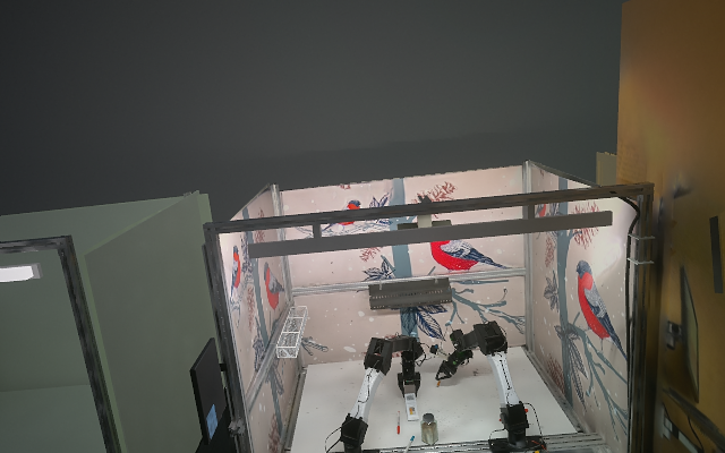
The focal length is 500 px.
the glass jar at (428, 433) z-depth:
6.2 ft
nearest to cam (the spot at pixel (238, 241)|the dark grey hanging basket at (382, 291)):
the spot at pixel (238, 241)
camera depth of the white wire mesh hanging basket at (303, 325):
7.5 ft
